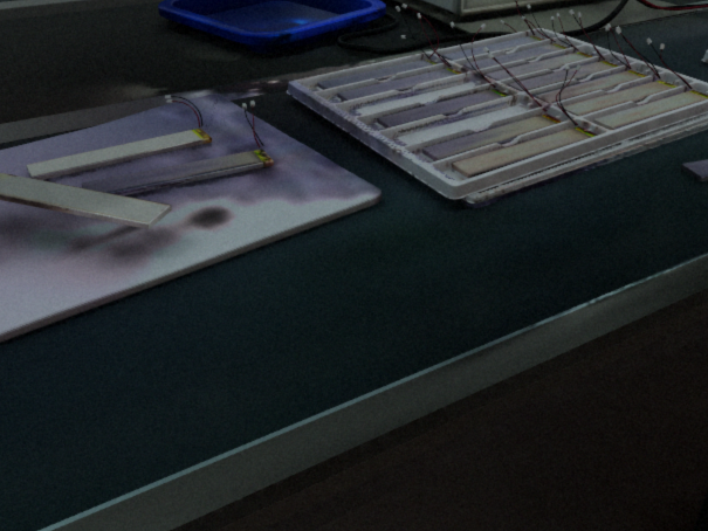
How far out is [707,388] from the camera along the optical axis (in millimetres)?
1377

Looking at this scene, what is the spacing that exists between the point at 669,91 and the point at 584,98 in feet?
0.260

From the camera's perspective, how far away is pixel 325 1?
3.134ft

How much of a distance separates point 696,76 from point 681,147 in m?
0.190

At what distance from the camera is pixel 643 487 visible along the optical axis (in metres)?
1.190

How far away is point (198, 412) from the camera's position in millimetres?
324

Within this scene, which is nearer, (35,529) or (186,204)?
(35,529)

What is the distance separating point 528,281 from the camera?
1.319 ft

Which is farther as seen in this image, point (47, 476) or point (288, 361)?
point (288, 361)

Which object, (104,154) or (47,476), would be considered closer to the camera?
(47,476)

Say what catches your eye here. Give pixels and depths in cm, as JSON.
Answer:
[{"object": "blue parts tray", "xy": [293, 2], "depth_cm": 99.7}, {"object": "black power cable", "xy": [393, 52], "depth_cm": 78.3}]

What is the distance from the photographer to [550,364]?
46.01 inches

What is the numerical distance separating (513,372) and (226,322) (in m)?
0.154

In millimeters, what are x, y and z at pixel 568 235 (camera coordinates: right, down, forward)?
(136, -19, 442)

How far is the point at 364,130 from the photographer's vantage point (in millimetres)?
542

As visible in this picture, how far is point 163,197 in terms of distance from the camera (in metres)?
0.478

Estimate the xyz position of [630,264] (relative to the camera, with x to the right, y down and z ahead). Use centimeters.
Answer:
(16.4, 0.0, 41.4)

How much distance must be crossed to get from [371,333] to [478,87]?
1.089 feet
